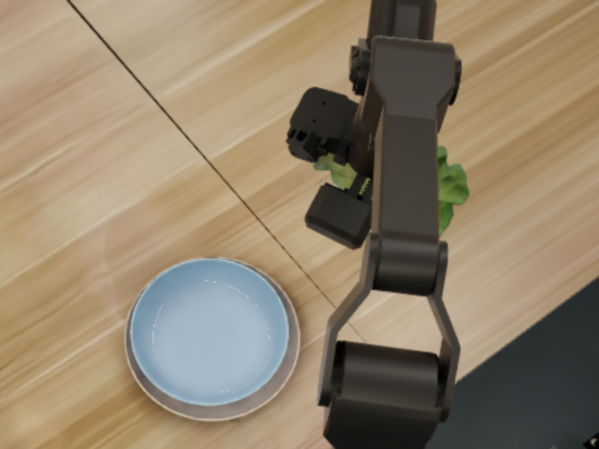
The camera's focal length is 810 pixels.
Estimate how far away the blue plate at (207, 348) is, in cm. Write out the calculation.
Actual size ≈ 19.5 cm
Edges: (129, 332), (288, 332)
Apparent size = 288 - 129 = 159 px
Distance from the camera = focal length × actual size / apparent size = 810 × 19.5 / 159 = 99.3 cm
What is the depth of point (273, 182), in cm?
112.1
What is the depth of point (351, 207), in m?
0.77
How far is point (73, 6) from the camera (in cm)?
126.4
